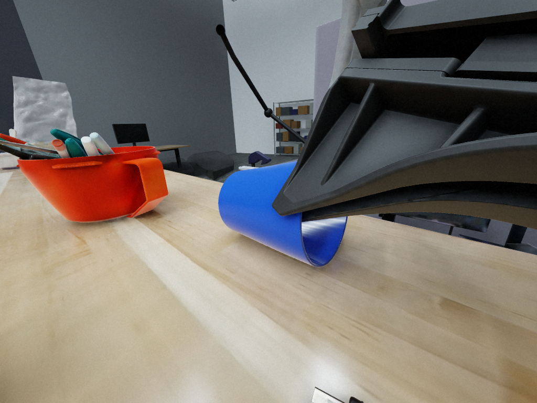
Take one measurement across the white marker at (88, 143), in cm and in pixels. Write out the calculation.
Physical size ≈ 2.1 cm
Edges: (84, 136), (94, 155)
Size in the image = √((94 - 84)² + (155 - 136)²) = 21 px
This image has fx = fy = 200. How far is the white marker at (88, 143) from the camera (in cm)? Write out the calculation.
Depth = focal length × physical size / size in the image = 200 × 2.1 / 21 = 20.0 cm
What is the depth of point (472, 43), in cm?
7.3
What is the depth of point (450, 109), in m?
0.07
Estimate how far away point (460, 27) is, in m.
0.07
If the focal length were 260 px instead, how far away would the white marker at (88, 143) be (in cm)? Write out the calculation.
Depth = focal length × physical size / size in the image = 260 × 2.1 / 21 = 26.0 cm
